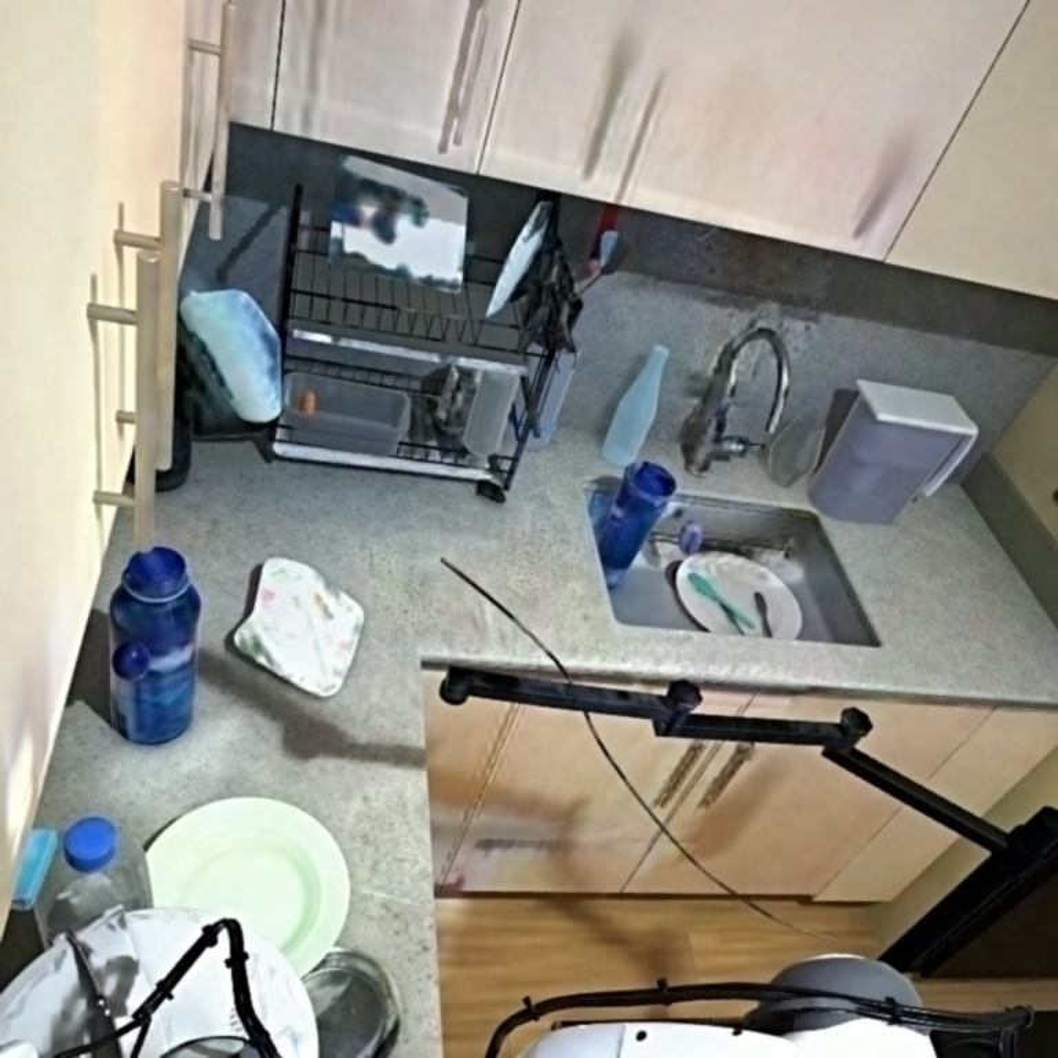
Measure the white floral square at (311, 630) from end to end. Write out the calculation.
Actual size ≈ 15.4 cm
Edge pixels: (255, 606), (355, 649)
Size in the image = √((355 - 255)² + (649 - 606)²) = 109 px
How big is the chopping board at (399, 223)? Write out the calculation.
Actual size ≈ 21.3 cm
Edge pixels: (333, 209), (465, 238)
Size in the image = √((465 - 333)² + (238 - 209)²) = 135 px
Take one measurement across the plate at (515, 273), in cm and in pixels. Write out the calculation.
Actual size ≈ 20.9 cm
Edge pixels: (486, 318), (551, 202)
Size in the image = √((551 - 486)² + (318 - 202)²) = 133 px
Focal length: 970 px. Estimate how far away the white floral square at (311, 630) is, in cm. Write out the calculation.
Distance = focal length × actual size / size in the image = 970 × 15.4 / 109 = 137.0 cm
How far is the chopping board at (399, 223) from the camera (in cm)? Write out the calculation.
Distance = focal length × actual size / size in the image = 970 × 21.3 / 135 = 153.0 cm
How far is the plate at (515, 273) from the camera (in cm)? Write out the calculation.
Distance = focal length × actual size / size in the image = 970 × 20.9 / 133 = 152.4 cm
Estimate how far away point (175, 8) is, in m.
0.69
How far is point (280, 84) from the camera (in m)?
1.19
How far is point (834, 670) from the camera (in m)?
1.65
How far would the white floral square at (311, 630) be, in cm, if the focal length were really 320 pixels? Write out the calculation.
Distance = focal length × actual size / size in the image = 320 × 15.4 / 109 = 45.2 cm
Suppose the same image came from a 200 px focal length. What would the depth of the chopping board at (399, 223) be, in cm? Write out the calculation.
Distance = focal length × actual size / size in the image = 200 × 21.3 / 135 = 31.6 cm
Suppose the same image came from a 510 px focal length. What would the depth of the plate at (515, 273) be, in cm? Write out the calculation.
Distance = focal length × actual size / size in the image = 510 × 20.9 / 133 = 80.1 cm
